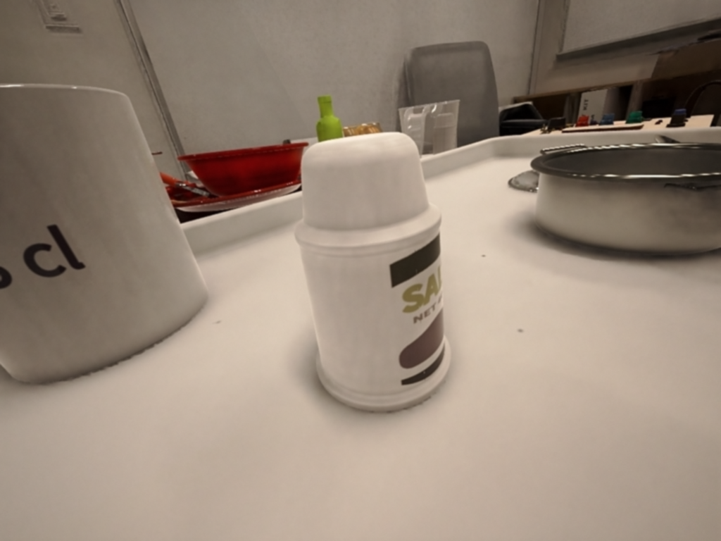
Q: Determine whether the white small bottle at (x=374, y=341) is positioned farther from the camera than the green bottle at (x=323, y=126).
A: No
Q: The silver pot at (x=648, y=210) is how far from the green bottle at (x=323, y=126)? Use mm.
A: 424 mm
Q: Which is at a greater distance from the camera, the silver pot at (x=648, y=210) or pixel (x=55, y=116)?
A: The silver pot at (x=648, y=210)
